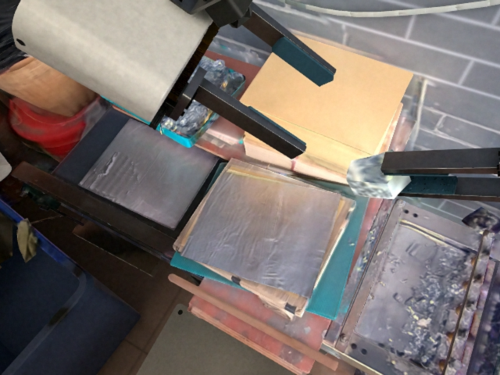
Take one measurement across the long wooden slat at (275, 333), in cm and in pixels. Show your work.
Real span ≈ 33.1 cm
Edge pixels: (168, 275), (337, 367)
Span in pixels = √((337 - 168)² + (367 - 275)²) = 192 px
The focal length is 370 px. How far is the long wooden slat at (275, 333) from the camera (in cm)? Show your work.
Distance from the camera = focal length · real span / span in pixels = 370 · 33.1 / 192 = 63.8 cm
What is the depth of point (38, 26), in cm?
20.3
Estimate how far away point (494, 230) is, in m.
0.69
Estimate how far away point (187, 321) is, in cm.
93.8
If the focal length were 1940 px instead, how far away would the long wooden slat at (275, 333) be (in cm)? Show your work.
Distance from the camera = focal length · real span / span in pixels = 1940 · 33.1 / 192 = 334.4 cm
